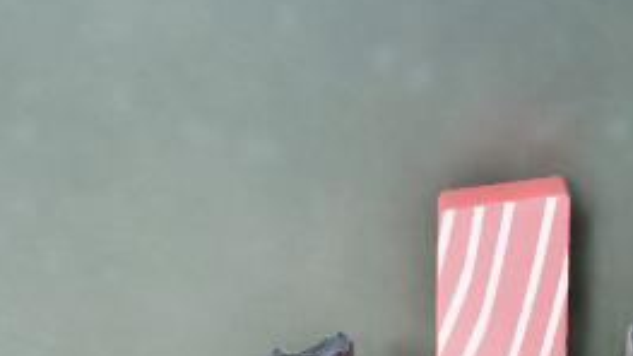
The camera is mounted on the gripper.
[request] Please determine how far apart point (622, 215) and point (273, 155) are. (in centimeters)
[reply] 6.5 centimetres
[request] What's the z-distance of point (622, 215) from the camera in centimeters?
[reply] 14.3 centimetres
[request] How far apart, point to point, are point (617, 6) and point (241, 210) in centimeters?
[reply] 7.5 centimetres
[request] Need to know the nearer one: point (617, 6) or point (241, 210).
[reply] point (617, 6)
[request] Taking depth into account, what's the distance between point (393, 227) and point (10, 61) in centimeters?
[reply] 7.2 centimetres
[request] Say the depth of point (10, 61). (in centimeters)
[reply] 15.2 centimetres
